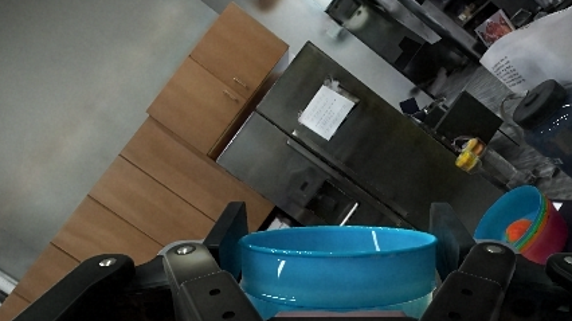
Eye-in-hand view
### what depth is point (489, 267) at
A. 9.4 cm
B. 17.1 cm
A. 9.4 cm

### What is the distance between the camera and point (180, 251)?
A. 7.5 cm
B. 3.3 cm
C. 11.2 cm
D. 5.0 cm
C. 11.2 cm

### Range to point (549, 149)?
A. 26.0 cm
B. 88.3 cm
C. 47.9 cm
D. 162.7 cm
C. 47.9 cm

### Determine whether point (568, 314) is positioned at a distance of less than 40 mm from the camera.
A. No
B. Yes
A. No

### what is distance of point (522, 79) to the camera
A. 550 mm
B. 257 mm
A. 550 mm

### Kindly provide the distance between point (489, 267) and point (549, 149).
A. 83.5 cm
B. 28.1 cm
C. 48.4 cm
C. 48.4 cm

